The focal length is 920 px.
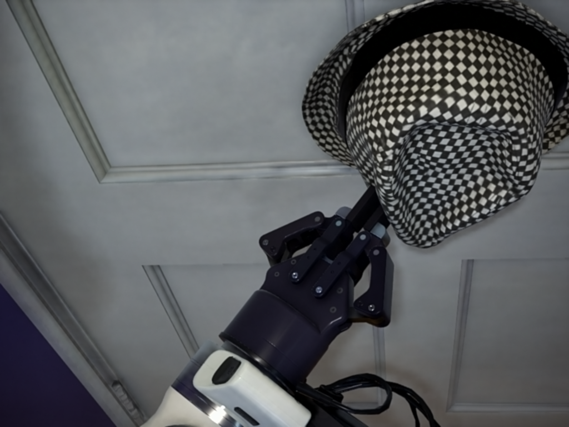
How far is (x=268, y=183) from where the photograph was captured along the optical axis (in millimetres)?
930

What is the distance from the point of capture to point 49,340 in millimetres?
1236

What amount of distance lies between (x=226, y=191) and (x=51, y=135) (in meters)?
0.184

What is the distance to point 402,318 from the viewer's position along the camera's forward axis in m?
1.189

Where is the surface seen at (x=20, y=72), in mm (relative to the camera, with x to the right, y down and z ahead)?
(-228, -122, 795)

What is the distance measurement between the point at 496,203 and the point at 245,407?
26.1cm

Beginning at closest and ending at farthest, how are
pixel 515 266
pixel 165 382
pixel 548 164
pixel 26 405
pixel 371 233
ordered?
pixel 371 233 < pixel 548 164 < pixel 515 266 < pixel 165 382 < pixel 26 405

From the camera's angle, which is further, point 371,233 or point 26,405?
point 26,405

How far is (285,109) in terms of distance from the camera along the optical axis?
845 mm

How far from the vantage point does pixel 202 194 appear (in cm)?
95.2

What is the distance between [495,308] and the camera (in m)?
1.178

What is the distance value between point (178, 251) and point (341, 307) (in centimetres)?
37.9

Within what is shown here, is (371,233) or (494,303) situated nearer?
(371,233)

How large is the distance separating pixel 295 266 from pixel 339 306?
5.1cm

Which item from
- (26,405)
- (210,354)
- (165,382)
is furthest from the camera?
(26,405)

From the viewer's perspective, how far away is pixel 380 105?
700 mm

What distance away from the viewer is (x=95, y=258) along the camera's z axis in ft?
3.539

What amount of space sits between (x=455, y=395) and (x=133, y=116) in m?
0.799

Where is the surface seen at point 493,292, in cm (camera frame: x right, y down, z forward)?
(25.9, 9.7, 114.0)

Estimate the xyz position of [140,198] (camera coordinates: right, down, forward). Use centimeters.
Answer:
(-15.0, -1.6, 96.1)

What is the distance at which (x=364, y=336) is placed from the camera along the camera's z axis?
4.153 feet

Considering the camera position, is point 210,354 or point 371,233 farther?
point 371,233

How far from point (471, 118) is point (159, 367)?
32.28 inches
